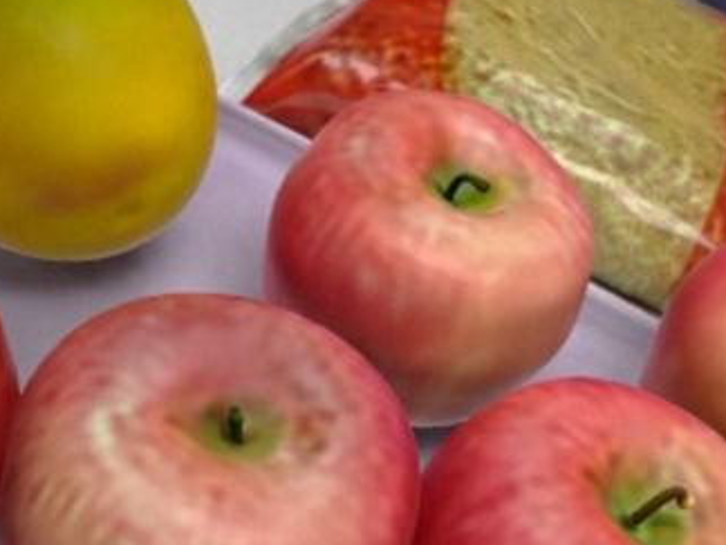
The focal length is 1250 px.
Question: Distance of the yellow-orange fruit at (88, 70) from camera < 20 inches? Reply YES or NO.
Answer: YES.

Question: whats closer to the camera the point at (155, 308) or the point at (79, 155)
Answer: The point at (155, 308).

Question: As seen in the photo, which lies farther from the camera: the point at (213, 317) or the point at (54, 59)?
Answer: The point at (54, 59).

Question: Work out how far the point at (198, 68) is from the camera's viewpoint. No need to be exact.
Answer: 12 inches.

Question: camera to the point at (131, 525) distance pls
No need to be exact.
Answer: 8 inches.

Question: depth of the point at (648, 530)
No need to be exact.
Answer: 10 inches.

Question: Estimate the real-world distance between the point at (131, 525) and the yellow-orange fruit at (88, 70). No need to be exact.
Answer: 5 inches.

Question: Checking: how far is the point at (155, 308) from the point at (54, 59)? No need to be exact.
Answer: 3 inches.

